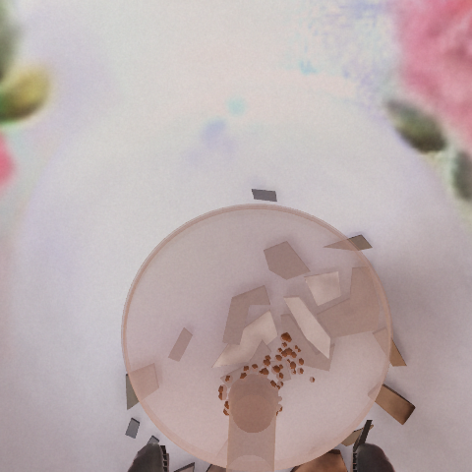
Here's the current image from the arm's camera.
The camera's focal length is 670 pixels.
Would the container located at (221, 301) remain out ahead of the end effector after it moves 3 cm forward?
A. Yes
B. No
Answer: A
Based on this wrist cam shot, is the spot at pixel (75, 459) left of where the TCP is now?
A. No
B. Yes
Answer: B
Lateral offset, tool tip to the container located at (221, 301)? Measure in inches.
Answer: Left: 0.5 in.
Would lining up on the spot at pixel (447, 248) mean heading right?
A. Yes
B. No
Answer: A
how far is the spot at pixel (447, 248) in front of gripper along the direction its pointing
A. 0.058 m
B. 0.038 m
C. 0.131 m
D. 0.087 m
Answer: D
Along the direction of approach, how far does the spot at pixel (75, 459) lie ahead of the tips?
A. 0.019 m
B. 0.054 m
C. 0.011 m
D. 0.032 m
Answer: B
